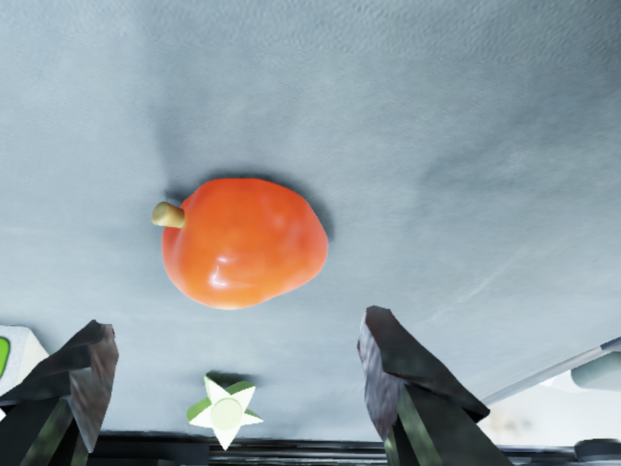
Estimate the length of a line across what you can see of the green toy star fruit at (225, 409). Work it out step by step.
Physical size: about 3.6 cm
Opposite edges: (212, 427), (246, 382)
Size in pixels = sqrt((246 - 212)^2 + (427 - 382)^2) = 56 px
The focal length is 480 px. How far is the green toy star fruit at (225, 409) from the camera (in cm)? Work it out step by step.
Depth = focal length * physical size / size in pixels = 480 * 3.6 / 56 = 30.9 cm
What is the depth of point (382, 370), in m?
0.108
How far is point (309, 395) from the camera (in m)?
0.357
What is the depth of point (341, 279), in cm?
19.1
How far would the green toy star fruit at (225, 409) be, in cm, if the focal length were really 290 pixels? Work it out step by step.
Depth = focal length * physical size / size in pixels = 290 * 3.6 / 56 = 18.6 cm
